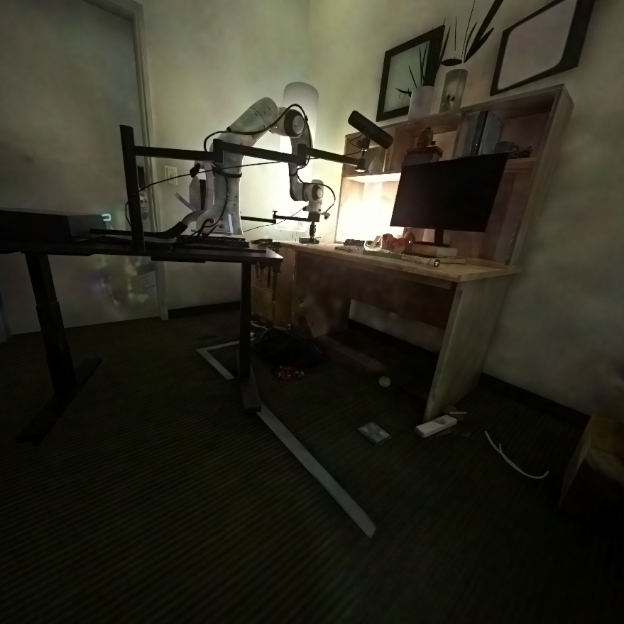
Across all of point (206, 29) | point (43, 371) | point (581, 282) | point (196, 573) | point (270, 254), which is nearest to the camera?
point (196, 573)

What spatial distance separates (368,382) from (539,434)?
34.29 inches

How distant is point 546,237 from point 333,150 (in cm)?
179.0

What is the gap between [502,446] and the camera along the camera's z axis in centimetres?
127.3

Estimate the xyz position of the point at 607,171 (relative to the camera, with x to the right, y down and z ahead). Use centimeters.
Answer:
(133.1, -63.2, 127.7)

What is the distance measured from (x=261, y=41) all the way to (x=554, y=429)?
11.110ft

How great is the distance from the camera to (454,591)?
727mm

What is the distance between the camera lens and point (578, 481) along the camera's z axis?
929mm

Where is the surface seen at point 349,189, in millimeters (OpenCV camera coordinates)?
(283, -934, 2154)

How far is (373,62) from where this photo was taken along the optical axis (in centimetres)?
208.3

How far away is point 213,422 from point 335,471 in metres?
0.588

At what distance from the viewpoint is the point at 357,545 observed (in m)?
0.814

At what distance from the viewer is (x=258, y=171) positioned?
2591 mm

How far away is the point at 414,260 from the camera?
48.65 inches

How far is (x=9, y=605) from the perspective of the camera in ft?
2.041

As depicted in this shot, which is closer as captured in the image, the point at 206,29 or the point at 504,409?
the point at 504,409

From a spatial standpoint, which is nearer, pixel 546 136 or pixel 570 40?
pixel 546 136
